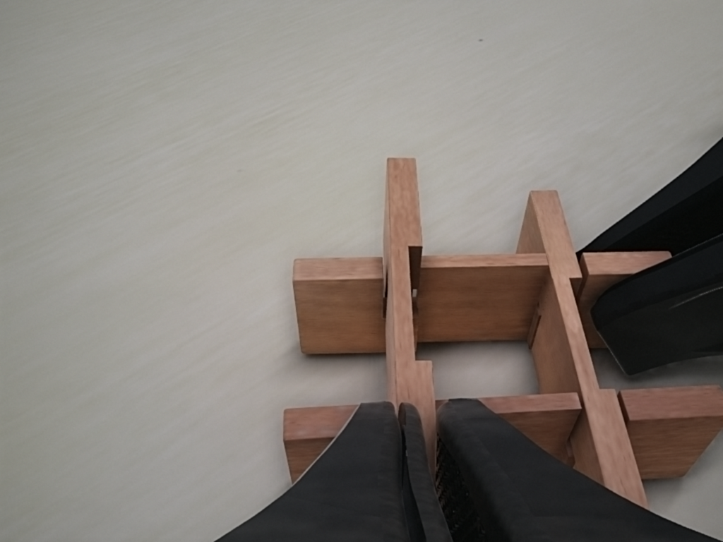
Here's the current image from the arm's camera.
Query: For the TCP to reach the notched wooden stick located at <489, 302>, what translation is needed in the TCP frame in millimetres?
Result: 18 right, 10 up, 46 forward
